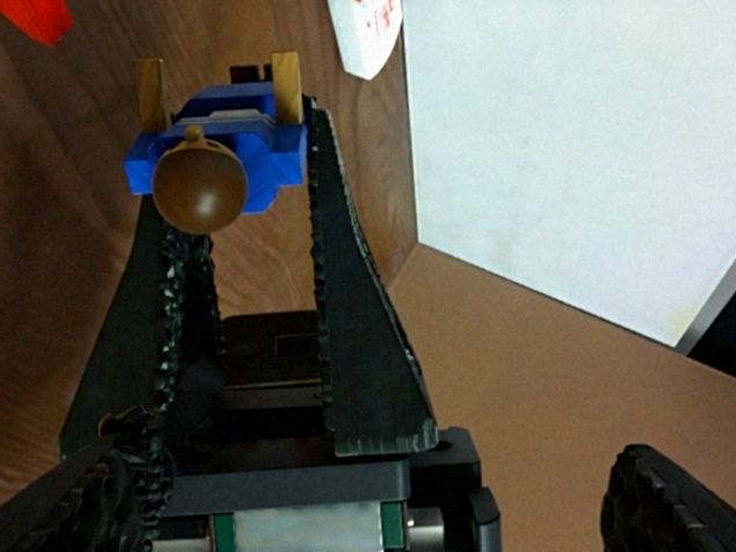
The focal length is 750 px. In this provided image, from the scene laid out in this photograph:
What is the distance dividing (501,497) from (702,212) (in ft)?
1.267

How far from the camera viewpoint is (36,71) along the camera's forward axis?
0.346m

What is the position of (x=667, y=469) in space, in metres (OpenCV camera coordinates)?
(0.034, 0.022, 0.084)

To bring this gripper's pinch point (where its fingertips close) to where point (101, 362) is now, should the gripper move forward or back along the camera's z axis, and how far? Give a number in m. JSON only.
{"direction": "forward", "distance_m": 0.057}

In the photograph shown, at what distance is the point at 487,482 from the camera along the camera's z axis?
2.852 ft

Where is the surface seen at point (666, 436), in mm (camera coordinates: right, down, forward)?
(348, 187, 875)

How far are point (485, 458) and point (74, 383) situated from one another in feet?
1.785

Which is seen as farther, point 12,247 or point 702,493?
point 12,247

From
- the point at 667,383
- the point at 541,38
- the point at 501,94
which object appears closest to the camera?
the point at 541,38

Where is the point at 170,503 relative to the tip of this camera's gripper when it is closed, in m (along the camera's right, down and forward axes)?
(-0.041, 0.020, 0.052)

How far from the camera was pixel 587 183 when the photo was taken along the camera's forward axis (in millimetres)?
747

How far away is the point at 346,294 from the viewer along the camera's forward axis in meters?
0.155

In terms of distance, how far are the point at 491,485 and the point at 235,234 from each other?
471mm

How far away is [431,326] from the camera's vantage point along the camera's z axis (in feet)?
3.178

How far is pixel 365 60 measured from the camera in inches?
23.21

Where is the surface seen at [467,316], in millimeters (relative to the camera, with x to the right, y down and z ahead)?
(129, 53, 970)

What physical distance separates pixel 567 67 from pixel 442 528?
1.803 feet

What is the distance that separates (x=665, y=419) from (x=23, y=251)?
74.9 cm

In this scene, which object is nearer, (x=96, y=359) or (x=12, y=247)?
(x=96, y=359)

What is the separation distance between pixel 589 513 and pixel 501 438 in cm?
12.6

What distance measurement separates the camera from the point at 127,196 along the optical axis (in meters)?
0.440

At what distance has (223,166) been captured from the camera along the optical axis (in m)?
0.121

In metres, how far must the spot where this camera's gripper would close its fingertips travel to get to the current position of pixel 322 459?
0.057

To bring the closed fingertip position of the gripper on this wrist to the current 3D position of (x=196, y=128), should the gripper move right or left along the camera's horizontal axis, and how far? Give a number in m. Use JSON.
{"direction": "left", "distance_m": 0.030}

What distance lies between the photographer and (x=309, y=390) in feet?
0.692

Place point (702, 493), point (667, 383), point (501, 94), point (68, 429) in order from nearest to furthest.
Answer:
point (702, 493)
point (68, 429)
point (501, 94)
point (667, 383)

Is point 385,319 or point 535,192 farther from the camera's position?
point 535,192
